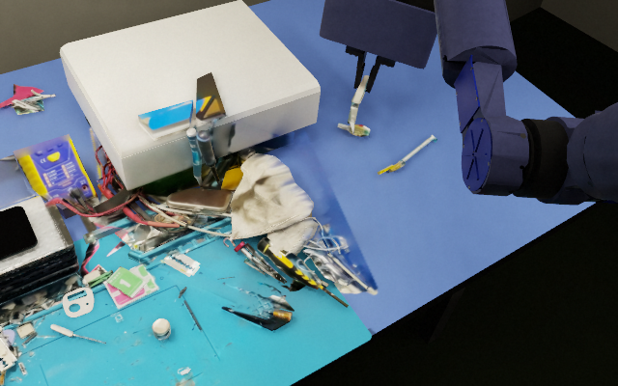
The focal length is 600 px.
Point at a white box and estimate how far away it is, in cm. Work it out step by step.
Position in the image: (271, 83)
Endpoints: (87, 120), (287, 48)
Span in pixels = √((287 − 87)² + (120 − 48)²) = 213 px
Physical span ≈ 27.8 cm
Distance from the camera = focal length × physical span / span in pixels = 600 × 27.8 / 213 = 78.3 cm
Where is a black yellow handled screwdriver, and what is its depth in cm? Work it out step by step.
Position in the image: (289, 265)
Endpoints: (259, 241), (347, 307)
Span in pixels = √((347 − 259)² + (307 − 241)²) = 110 px
Physical span ≈ 12.9 cm
Distance from the camera = focal length × physical span / span in pixels = 600 × 12.9 / 110 = 70.4 cm
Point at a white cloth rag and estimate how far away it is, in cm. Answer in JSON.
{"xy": [284, 209], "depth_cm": 73.2}
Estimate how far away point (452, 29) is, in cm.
53.5
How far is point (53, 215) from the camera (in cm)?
68.2
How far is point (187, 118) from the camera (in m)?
0.700
